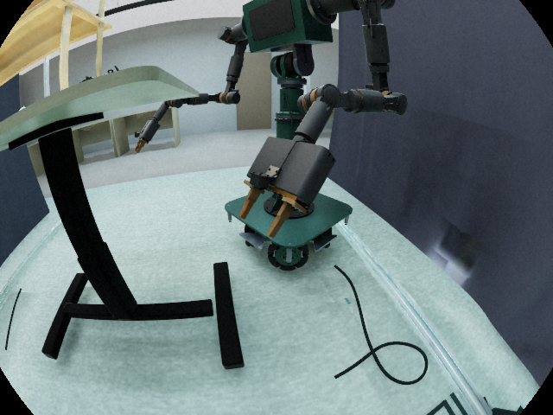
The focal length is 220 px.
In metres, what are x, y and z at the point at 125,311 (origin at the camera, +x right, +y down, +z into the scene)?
(-0.524, 0.362, 0.579)

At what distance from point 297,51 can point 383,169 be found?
0.983 meters

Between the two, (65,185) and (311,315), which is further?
(311,315)

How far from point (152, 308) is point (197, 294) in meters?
0.235

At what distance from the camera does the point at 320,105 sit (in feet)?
1.206

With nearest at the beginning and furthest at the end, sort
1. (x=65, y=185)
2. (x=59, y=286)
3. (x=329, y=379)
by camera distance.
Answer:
(x=65, y=185) → (x=329, y=379) → (x=59, y=286)

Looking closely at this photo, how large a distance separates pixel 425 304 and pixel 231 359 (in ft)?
2.753

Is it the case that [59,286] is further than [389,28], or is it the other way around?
[389,28]

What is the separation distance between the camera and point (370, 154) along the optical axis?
1.460 m

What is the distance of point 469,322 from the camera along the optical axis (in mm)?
617

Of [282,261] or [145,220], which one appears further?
[145,220]

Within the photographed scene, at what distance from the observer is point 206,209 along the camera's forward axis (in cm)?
156.8

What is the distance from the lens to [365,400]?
45.5 centimetres

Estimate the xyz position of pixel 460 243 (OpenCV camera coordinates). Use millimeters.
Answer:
(907, 177, 812)

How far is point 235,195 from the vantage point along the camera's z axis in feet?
5.856

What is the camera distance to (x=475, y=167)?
68.4 centimetres

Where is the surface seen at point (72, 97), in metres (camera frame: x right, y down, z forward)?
(-0.210, -0.113, 0.135)

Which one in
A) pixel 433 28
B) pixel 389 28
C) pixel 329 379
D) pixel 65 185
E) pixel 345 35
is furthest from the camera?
pixel 345 35

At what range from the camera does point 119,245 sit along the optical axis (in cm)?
112.7

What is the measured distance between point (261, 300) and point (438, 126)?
46.94 inches

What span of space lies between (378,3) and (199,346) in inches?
48.39

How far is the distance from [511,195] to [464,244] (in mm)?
352

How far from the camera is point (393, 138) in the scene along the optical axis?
1204 mm
